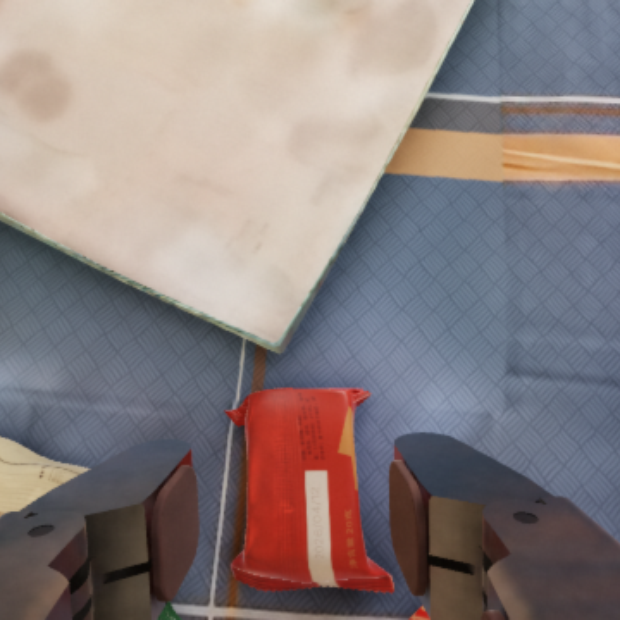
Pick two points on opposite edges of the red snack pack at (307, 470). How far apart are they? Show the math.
Real size ~ 7.3 cm
Edge pixels: (304, 389), (313, 586)
Size in the image = sqrt((313 - 304)**2 + (586 - 389)**2) = 197 px
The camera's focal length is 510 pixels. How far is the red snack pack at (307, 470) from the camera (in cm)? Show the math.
Depth = focal length * real size / size in the image = 510 * 7.3 / 197 = 18.9 cm
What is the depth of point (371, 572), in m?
0.19
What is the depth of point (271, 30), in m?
0.27
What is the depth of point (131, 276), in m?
0.23
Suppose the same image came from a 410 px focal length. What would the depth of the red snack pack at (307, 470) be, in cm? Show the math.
Depth = focal length * real size / size in the image = 410 * 7.3 / 197 = 15.2 cm
